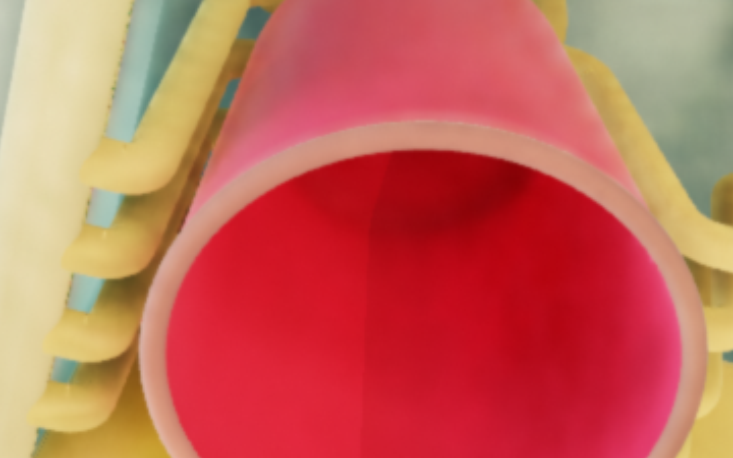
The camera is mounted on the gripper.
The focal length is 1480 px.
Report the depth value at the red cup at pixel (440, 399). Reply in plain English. Looking through the camera, the red cup at pixel (440, 399) is about 13.7 cm away.
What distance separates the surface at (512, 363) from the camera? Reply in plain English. The distance between the lens and the surface at (512, 363) is 13.8 cm.
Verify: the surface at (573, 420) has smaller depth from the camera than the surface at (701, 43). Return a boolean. true
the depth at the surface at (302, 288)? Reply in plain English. Seen from the camera, the surface at (302, 288) lies at a depth of 14.4 cm.
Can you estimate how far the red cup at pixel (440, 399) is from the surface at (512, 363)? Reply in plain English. Taking depth into account, the surface at (512, 363) and the red cup at pixel (440, 399) are 0.8 cm apart.
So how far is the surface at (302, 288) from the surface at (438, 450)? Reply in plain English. Measured point to point, the surface at (302, 288) and the surface at (438, 450) are 2.2 cm apart.
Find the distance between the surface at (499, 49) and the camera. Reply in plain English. Seen from the camera, the surface at (499, 49) lies at a depth of 11.9 cm.
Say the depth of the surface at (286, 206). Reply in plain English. The z-distance from the camera to the surface at (286, 206) is 15.1 cm.
